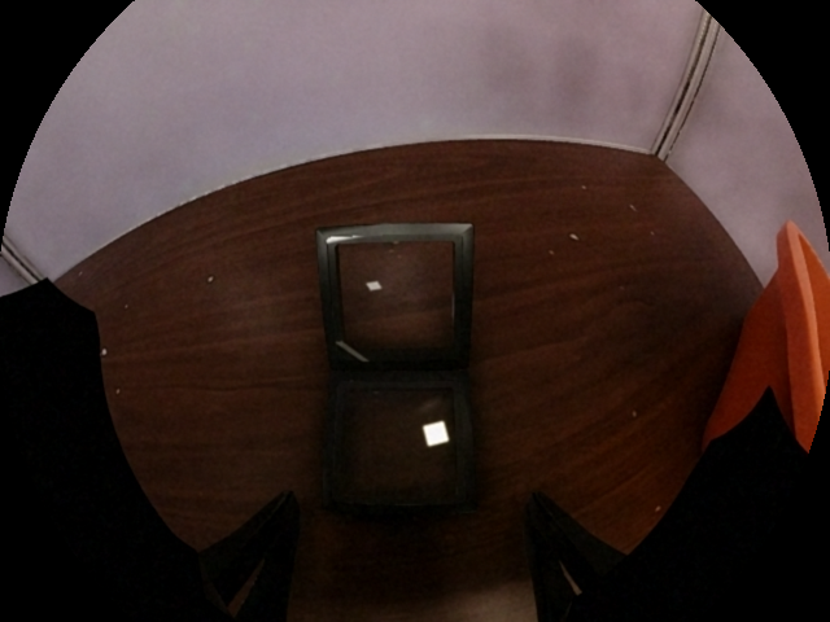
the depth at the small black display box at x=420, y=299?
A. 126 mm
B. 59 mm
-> A.
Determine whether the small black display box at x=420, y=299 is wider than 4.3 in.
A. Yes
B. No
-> B.
